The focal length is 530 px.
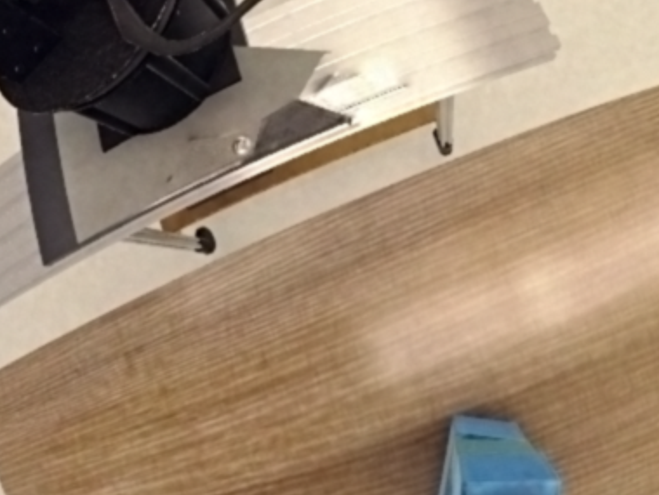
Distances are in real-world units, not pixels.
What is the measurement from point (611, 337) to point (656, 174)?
0.080 m

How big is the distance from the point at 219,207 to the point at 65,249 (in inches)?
22.83

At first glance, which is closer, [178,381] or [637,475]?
[637,475]

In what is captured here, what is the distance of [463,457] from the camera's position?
15.8 centimetres

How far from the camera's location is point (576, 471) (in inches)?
8.29

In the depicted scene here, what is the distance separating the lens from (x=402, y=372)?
231 millimetres

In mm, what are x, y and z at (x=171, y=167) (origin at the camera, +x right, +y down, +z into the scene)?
(-81, -40, 261)

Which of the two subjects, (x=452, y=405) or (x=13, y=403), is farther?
(x=13, y=403)

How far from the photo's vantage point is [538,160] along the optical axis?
0.736 ft

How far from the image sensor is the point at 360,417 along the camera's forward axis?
23.4 centimetres

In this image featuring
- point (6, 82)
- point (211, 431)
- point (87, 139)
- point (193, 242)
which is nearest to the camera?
point (6, 82)

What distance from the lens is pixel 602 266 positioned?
21.5cm

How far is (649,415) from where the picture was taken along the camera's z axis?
0.204m

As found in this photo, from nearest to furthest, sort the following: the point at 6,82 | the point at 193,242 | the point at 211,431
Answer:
the point at 6,82
the point at 211,431
the point at 193,242

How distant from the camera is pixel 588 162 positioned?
0.719ft

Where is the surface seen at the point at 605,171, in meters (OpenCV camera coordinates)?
(0.124, -0.036, 0.217)

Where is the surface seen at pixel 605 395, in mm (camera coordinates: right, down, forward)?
(123, 68, 210)

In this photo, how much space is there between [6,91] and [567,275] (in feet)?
0.864

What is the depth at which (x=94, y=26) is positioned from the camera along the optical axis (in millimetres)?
192

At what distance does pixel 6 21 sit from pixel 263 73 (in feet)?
0.417

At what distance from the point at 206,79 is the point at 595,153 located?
0.191 m

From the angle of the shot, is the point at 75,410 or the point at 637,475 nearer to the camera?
the point at 637,475

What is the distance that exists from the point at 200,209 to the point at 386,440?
2.249 ft
